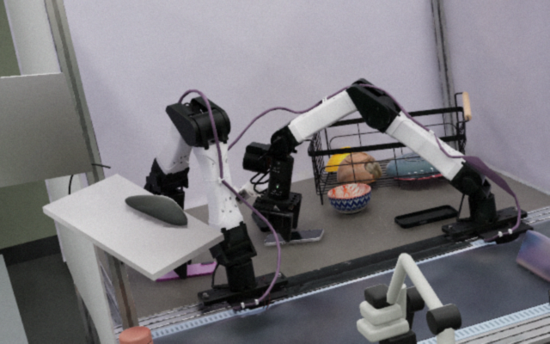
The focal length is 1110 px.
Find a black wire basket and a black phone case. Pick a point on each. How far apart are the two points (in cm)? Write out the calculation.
Black wire basket: at (314, 153), depth ≈ 298.4 cm
Black phone case: at (430, 217), depth ≈ 280.0 cm
Offset across the image ≈ 33.1 cm
Depth offset = 298.4 − 280.0 = 18.4 cm
Straight-line distance = √(offset across the image² + depth offset²) = √(33.1² + 18.4²) = 37.9 cm
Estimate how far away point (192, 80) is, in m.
3.173
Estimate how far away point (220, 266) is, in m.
2.721
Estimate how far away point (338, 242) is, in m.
2.749
